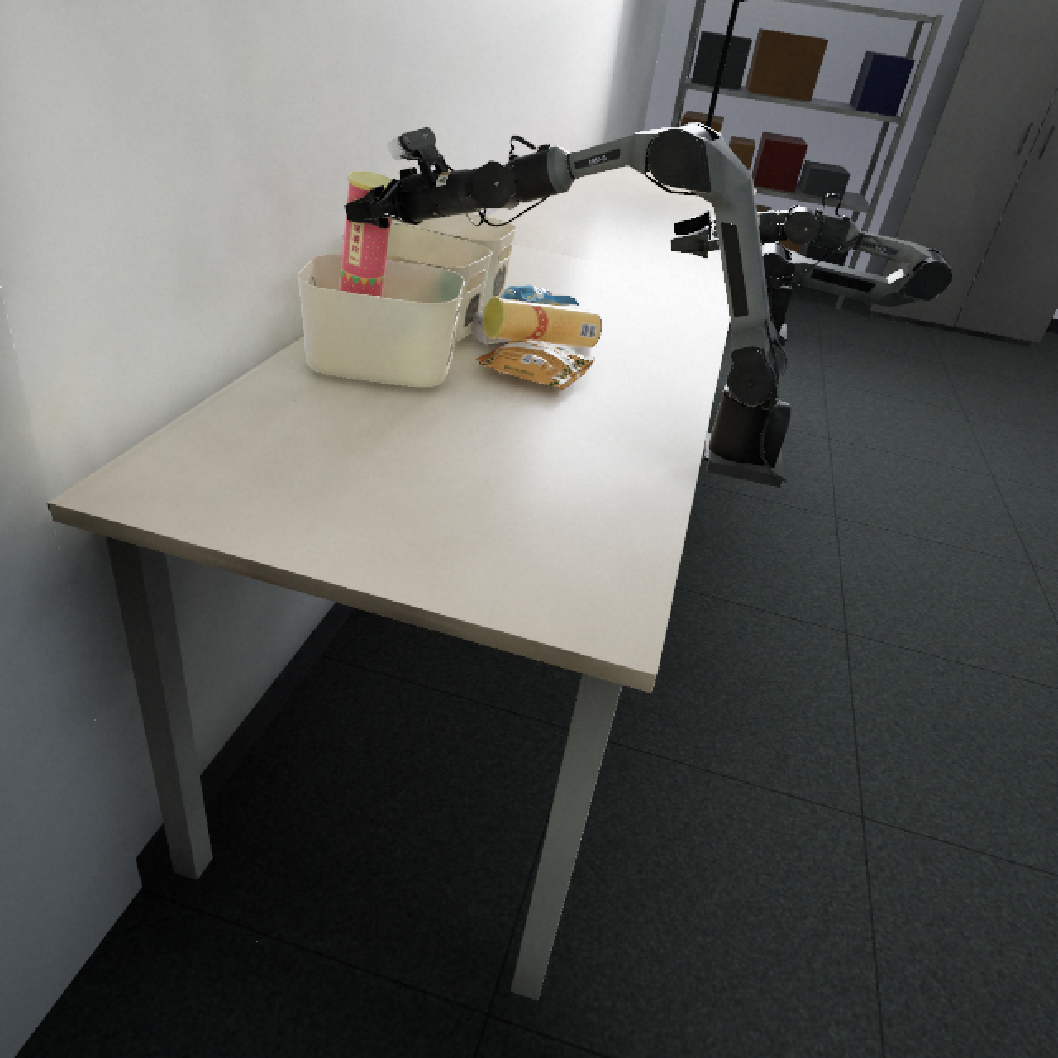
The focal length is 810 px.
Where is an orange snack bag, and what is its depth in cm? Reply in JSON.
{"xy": [529, 361], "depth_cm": 131.9}
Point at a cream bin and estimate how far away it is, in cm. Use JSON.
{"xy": [344, 334], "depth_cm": 121.2}
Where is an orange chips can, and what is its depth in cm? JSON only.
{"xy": [567, 319], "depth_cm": 142.4}
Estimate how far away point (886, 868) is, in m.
1.54
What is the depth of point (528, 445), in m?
1.16
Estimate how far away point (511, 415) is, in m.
1.23
